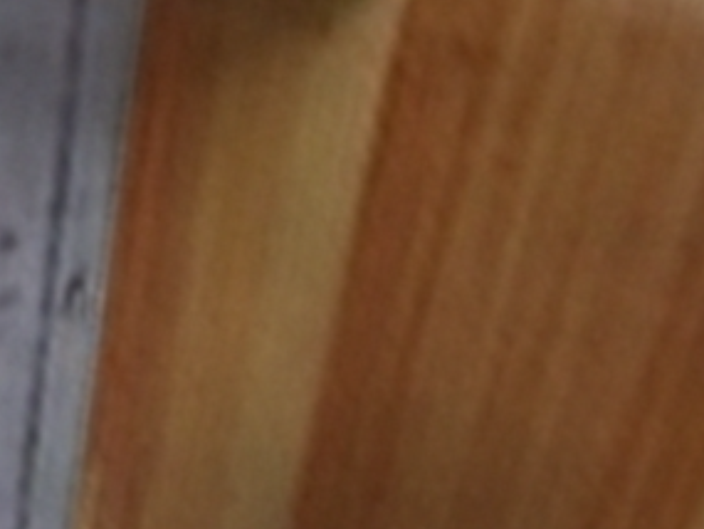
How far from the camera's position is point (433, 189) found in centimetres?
12.1

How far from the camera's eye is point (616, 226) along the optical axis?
0.109m

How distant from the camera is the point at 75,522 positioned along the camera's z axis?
0.170 metres

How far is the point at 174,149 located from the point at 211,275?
0.024 m

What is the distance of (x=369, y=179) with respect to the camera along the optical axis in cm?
12.6

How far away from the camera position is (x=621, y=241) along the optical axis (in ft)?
0.358

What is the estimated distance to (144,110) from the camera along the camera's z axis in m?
0.144

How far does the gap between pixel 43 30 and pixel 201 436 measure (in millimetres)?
79

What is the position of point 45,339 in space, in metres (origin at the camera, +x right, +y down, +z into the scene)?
(-0.058, 0.014, 0.145)

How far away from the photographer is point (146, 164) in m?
0.146

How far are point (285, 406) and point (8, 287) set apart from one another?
0.172 feet

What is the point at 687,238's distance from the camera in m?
0.105

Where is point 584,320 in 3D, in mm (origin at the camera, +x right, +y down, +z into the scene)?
(34, 8, 113)

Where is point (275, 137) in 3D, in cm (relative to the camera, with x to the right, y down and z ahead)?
(-1.3, -2.2, 13.3)

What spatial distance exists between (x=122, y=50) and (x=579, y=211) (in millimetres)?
86

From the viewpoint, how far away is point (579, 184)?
0.111 metres
